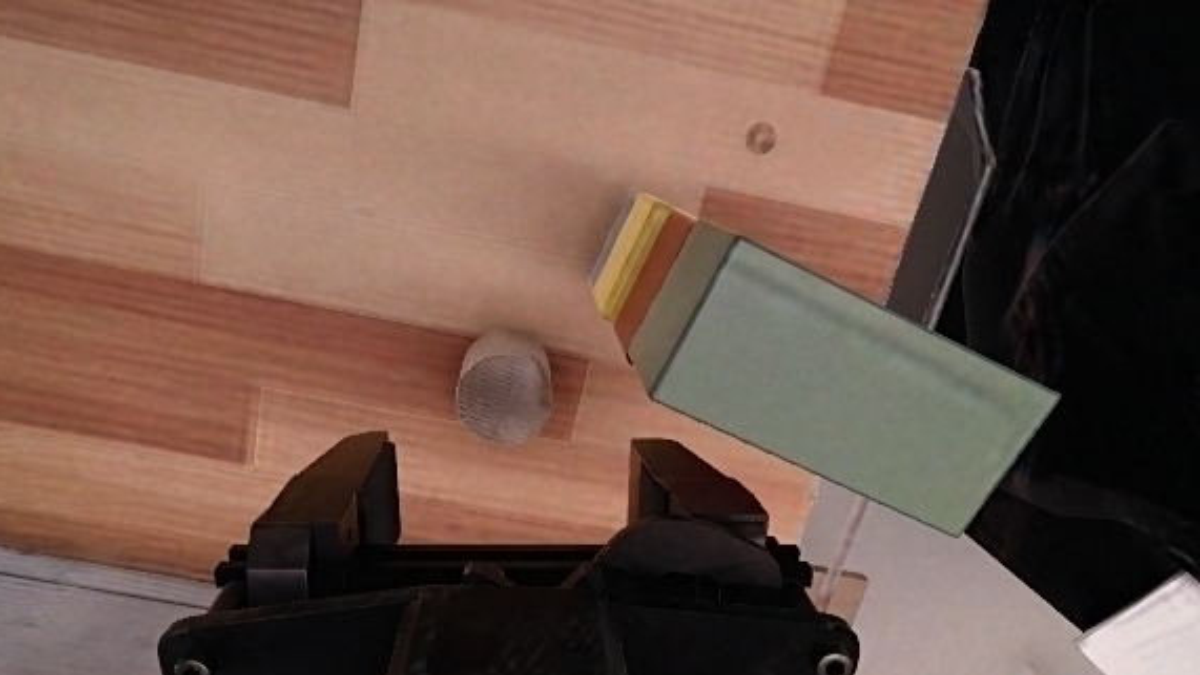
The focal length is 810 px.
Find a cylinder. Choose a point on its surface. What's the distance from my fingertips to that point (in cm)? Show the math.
Where the fingertips would meet: at (513, 482), depth ≈ 18.0 cm
Cylinder: at (486, 381), depth ≈ 23.4 cm
Forward = object depth − fingertip depth = 23.4 − 18.0 = 5.4 cm
Right of the fingertips ≈ -0.9 cm
Down from the fingertips ≈ -2.5 cm
Total distance = √(forward² + right² + down²) = √(5.4² + (-0.9)² + (-2.5)²) = 6.0 cm
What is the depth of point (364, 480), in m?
0.146
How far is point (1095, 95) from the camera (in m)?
0.320
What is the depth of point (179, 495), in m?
0.279
